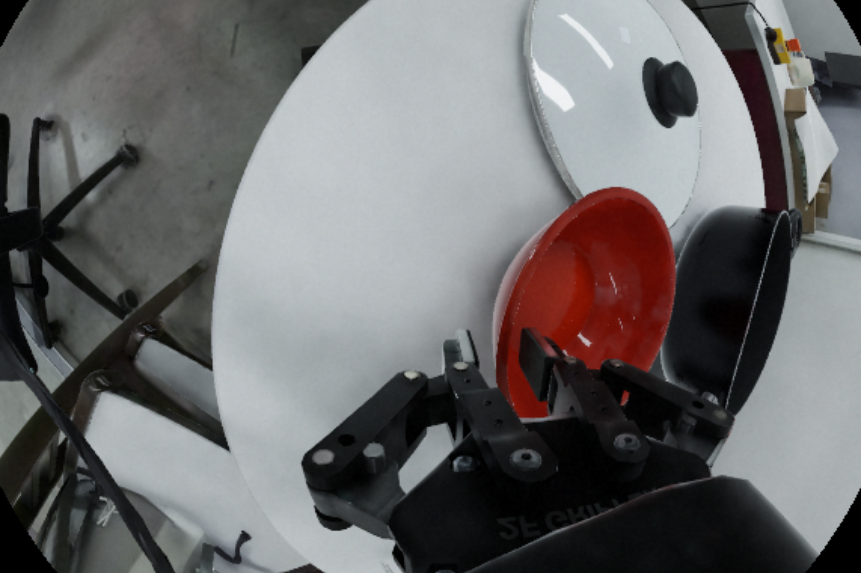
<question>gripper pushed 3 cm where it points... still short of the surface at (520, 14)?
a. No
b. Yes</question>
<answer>b</answer>
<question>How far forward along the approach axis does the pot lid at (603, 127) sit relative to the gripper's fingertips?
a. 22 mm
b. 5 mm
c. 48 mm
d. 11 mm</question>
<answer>c</answer>
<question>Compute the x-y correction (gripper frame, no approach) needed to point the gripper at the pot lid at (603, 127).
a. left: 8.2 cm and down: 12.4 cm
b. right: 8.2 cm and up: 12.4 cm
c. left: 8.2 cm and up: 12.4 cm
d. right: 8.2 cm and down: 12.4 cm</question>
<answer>b</answer>
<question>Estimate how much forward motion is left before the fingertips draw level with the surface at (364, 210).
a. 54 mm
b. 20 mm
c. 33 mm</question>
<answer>b</answer>
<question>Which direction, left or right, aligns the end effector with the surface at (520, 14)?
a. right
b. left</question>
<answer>a</answer>
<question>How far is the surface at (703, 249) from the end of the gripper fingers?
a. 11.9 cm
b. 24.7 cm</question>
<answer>b</answer>
